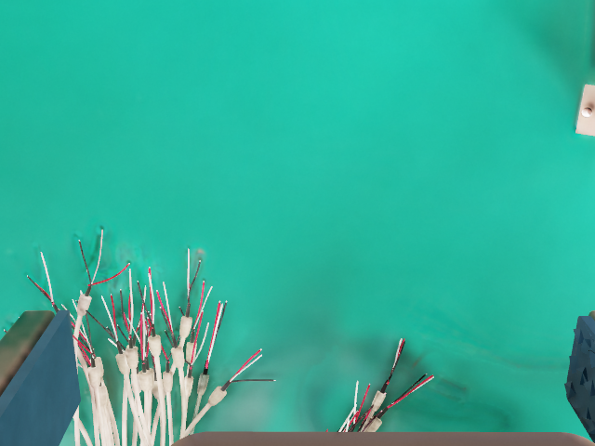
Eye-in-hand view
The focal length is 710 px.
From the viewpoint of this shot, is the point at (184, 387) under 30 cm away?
no
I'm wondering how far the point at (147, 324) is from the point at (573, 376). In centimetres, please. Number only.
52.7
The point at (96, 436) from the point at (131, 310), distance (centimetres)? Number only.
12.6
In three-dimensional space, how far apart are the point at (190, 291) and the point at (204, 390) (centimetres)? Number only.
8.9
